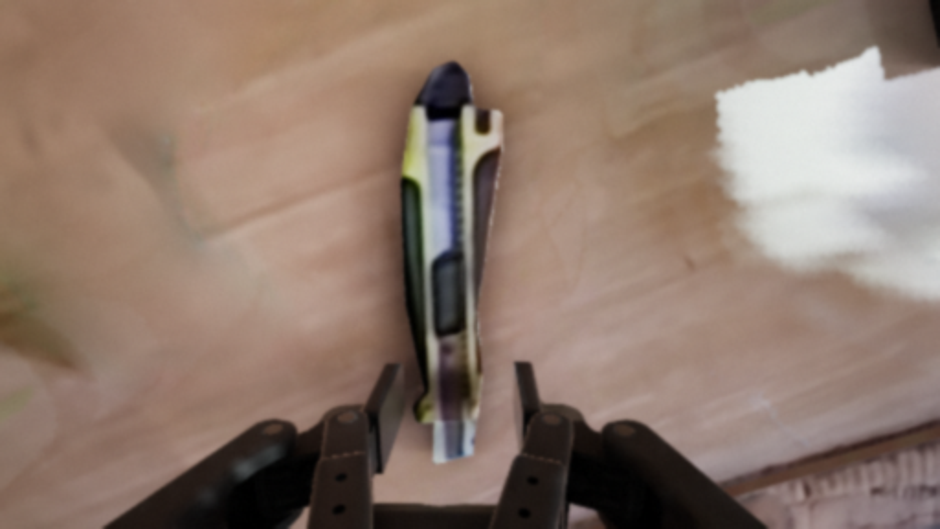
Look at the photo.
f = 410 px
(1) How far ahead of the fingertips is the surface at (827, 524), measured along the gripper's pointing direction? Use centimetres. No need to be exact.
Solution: The forward offset of the surface at (827, 524) from the gripper's fingertips along the gripper's axis is 2 centimetres.
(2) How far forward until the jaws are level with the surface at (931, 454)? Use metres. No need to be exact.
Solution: In the gripper's forward direction, the gap from the tips to the surface at (931, 454) measures 0.03 metres.
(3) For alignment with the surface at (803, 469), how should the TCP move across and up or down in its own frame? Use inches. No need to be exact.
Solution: The sideways and vertical offset from the gripper's axis to the surface at (803, 469) is 6 inches right and 2 inches down.
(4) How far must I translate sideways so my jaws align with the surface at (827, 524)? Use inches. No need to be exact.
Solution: The lateral offset of the surface at (827, 524) from the gripper fingertips is 7 inches right.
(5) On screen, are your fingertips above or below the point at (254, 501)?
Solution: The fingertips appear above the point at (254, 501) in the photo.
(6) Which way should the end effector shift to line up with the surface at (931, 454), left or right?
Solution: Aligning the TCP with the surface at (931, 454) requires a shift to the right.
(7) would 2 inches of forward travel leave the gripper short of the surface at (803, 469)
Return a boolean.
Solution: False
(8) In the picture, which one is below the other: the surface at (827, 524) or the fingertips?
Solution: In the picture, the surface at (827, 524) is below the fingertips.
